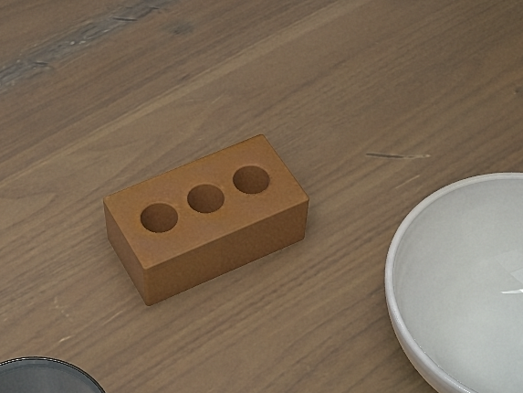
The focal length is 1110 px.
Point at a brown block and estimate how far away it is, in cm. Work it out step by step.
Location: (199, 233)
Endpoints: (117, 255), (295, 178)
Apparent size = sqrt((295 - 117)^2 + (255 - 178)^2) = 194 px
Real size: about 10.8 cm
Depth = focal length * real size / apparent size = 1110 * 10.8 / 194 = 61.8 cm
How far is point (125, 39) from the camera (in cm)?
73.7
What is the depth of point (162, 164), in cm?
67.6
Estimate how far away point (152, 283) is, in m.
0.601
